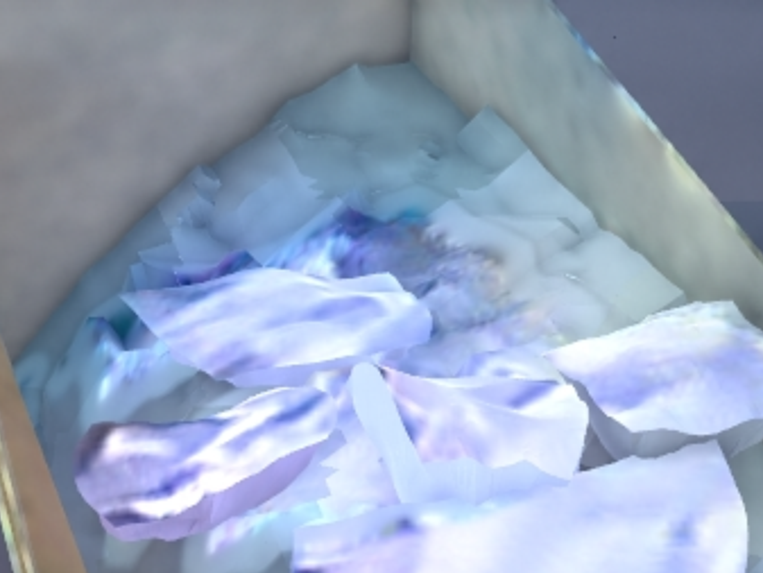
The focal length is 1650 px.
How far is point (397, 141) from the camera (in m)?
0.961
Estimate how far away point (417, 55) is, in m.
1.005
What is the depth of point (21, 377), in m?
1.068
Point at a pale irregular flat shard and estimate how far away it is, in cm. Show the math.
Location: (288, 320)
Edge pixels: (147, 327), (431, 327)
Apparent size = 431 - 147 = 284 px
Physical size: about 15.3 cm
Depth = focal length * physical size / apparent size = 1650 * 15.3 / 284 = 88.9 cm
